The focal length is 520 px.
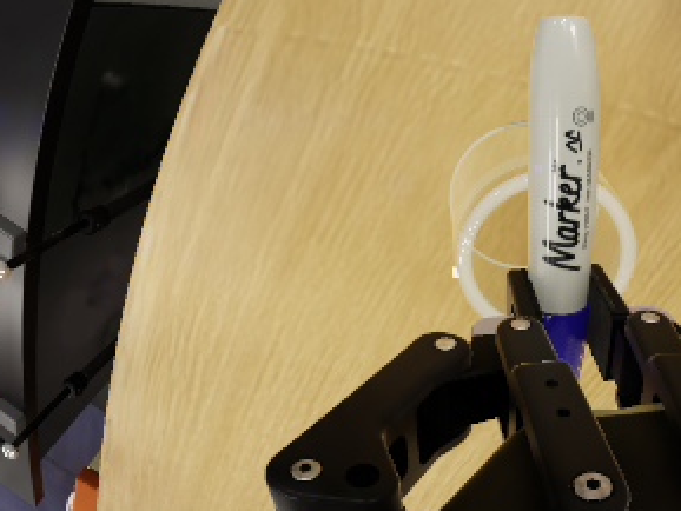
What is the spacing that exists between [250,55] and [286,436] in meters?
0.26

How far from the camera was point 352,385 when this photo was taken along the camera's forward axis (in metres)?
0.33

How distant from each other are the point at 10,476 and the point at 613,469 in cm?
68.7

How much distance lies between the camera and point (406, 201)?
279 millimetres

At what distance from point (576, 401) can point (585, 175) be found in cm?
6.9

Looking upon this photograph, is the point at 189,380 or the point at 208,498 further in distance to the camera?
the point at 208,498

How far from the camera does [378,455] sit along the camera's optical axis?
3.40 inches

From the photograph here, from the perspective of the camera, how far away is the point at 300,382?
342 mm

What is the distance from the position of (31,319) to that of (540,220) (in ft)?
1.44

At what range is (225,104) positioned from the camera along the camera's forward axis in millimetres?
279

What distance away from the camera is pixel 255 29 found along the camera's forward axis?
0.852ft

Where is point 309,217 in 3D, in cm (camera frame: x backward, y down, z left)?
(-29.5, -2.1, 1.7)

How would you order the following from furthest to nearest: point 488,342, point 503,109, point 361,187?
point 361,187 > point 503,109 > point 488,342

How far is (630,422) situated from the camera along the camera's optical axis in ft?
0.28

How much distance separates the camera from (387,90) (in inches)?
10.16

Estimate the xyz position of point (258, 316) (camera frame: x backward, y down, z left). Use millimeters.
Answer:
(-328, 38, 53)

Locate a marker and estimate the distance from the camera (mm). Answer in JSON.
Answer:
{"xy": [562, 147], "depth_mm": 125}

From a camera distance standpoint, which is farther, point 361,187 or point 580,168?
point 361,187
